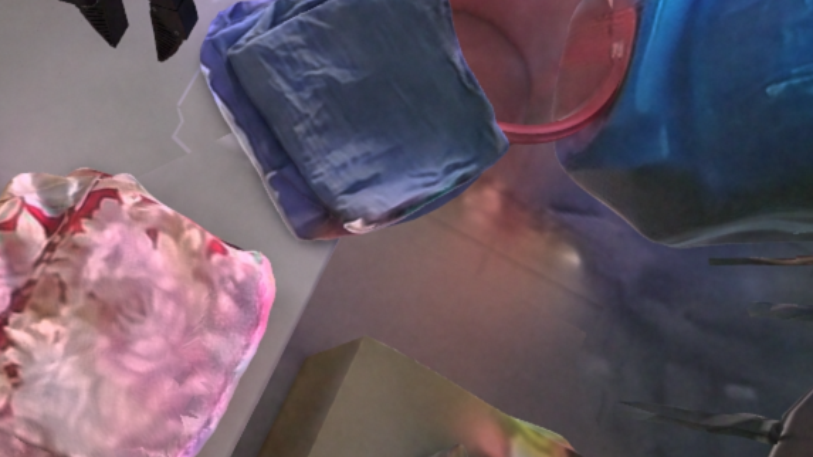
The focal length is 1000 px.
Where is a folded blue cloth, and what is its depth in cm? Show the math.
Position in the image: (389, 151)
Endpoints: (258, 147), (464, 59)
Apparent span = sqrt((464 - 258)^2 + (147 - 59)^2) = 224 px
True span ≈ 21.8 cm
Distance from the camera = focal length * true span / apparent span = 1000 * 21.8 / 224 = 97.3 cm
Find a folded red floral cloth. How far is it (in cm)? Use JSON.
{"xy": [85, 276], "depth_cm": 79.5}
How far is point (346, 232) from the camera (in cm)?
96.1
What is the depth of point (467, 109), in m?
0.971
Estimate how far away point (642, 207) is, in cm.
157.5
